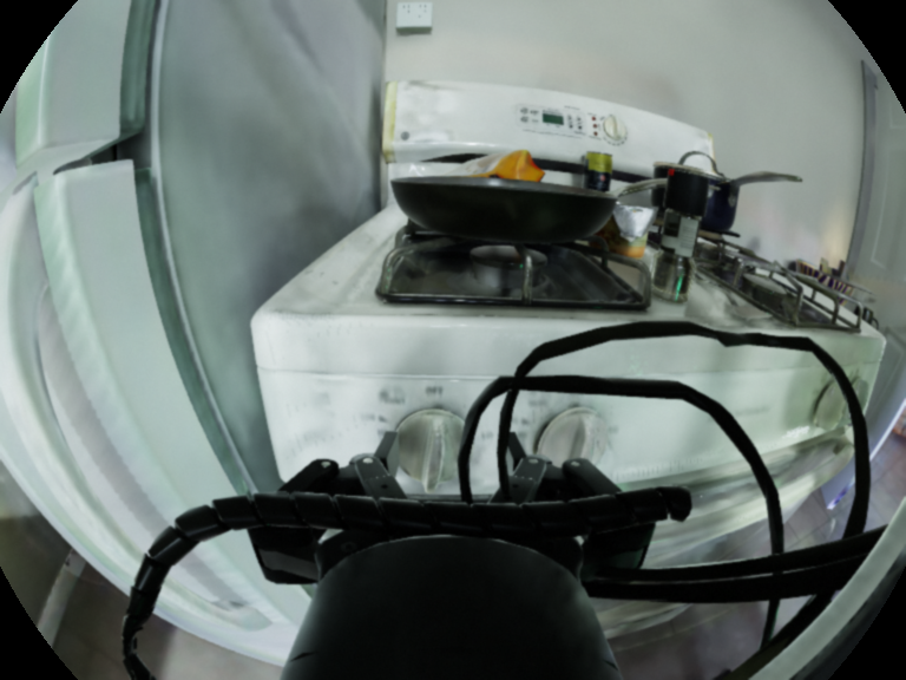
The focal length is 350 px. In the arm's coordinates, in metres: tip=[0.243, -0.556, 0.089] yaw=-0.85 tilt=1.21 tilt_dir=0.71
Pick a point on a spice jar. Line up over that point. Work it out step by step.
Spice jar: pixel (669, 288)
Going straight down, the gripper lands at: (450, 457)
Error right in the image ≈ 0.193 m
Error up in the image ≈ 0.111 m
Image right, in the arm's axes = (cos(yaw), sin(yaw)) = (cos(-0.85), sin(-0.85)) = (0.660, -0.751)
Image up, in the arm's axes = (-sin(yaw), cos(yaw)) = (0.751, 0.660)
Move = error right × image right + error up × image up = 0.193 × (0.660, -0.751) + 0.111 × (0.751, 0.660) = (0.211, -0.072) m
Goal = tip + move = (0.243, -0.556) + (0.211, -0.072) = (0.454, -0.628) m
Length of the move = √(0.211² + (-0.072)²) = 0.223 m
Lined up before moving (within 0.02 m)? 0.223 ≥ 0.02, so no
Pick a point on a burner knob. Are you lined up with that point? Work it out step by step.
Burner knob: pixel (834, 411)
Going straight down, the gripper lands at: (450, 457)
Error right in the image ≈ 0.416 m
Error up in the image ≈ -0.001 m
Image right, in the arm's axes = (cos(yaw), sin(yaw)) = (cos(-0.85), sin(-0.85)) = (0.660, -0.751)
Image up, in the arm's axes = (-sin(yaw), cos(yaw)) = (0.751, 0.660)
Move = error right × image right + error up × image up = 0.416 × (0.660, -0.751) + (-0.001) × (0.751, 0.660) = (0.274, -0.313) m
Goal = tip + move = (0.243, -0.556) + (0.274, -0.313) = (0.517, -0.869) m
Length of the move = √(0.274² + (-0.313)²) = 0.416 m
Lined up (within 0.02 m)? 0.416 ≥ 0.02, so no
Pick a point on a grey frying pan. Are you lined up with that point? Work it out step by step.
Grey frying pan: pixel (553, 218)
Going straight down, the gripper lands at: (450, 457)
Error right in the image ≈ 0.067 m
Error up in the image ≈ 0.087 m
Image right, in the arm's axes = (cos(yaw), sin(yaw)) = (cos(-0.85), sin(-0.85)) = (0.660, -0.751)
Image up, in the arm's axes = (-sin(yaw), cos(yaw)) = (0.751, 0.660)
Move = error right × image right + error up × image up = 0.067 × (0.660, -0.751) + 0.087 × (0.751, 0.660) = (0.110, 0.007) m
Goal = tip + move = (0.243, -0.556) + (0.110, 0.007) = (0.353, -0.549) m
Length of the move = √(0.110² + 0.007²) = 0.110 m
Lined up (within 0.02 m)? 0.110 ≥ 0.02, so no
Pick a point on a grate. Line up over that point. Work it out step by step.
Grate: pixel (381, 289)
Going straight down, the gripper lands at: (450, 457)
Error right in the image ≈ -0.050 m
Error up in the image ≈ 0.085 m
Image right, in the arm's axes = (cos(yaw), sin(yaw)) = (cos(-0.85), sin(-0.85)) = (0.660, -0.751)
Image up, in the arm's axes = (-sin(yaw), cos(yaw)) = (0.751, 0.660)
Move = error right × image right + error up × image up = -0.050 × (0.660, -0.751) + 0.085 × (0.751, 0.660) = (0.031, 0.094) m
Goal = tip + move = (0.243, -0.556) + (0.031, 0.094) = (0.274, -0.462) m
Length of the move = √(0.031² + 0.094²) = 0.099 m
Lined up before moving (within 0.02 m)? 0.099 ≥ 0.02, so no
